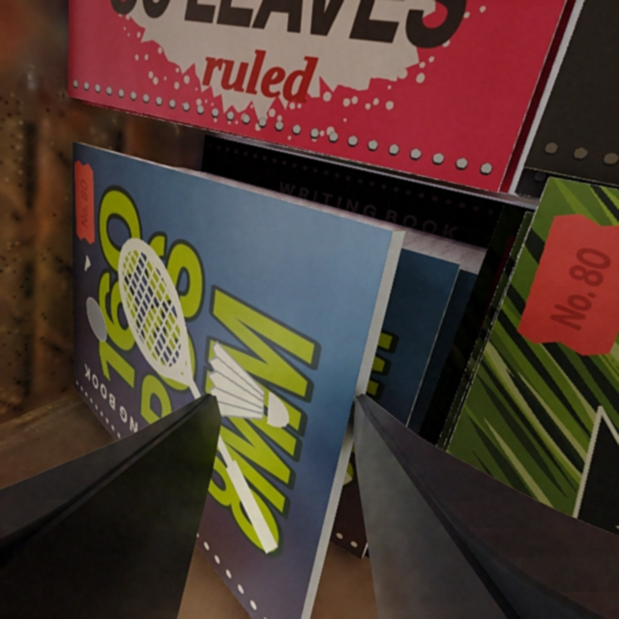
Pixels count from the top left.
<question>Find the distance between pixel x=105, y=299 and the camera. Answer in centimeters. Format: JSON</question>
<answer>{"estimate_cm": 20.9}</answer>
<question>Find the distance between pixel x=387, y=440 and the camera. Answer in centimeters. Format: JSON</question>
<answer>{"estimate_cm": 7.1}</answer>
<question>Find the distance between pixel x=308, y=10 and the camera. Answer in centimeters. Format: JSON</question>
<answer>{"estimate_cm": 14.3}</answer>
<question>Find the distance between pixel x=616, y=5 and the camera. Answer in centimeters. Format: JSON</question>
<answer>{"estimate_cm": 10.8}</answer>
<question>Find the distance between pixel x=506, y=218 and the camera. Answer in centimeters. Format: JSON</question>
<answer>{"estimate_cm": 14.2}</answer>
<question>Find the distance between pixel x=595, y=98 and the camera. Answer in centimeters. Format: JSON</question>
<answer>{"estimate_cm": 11.4}</answer>
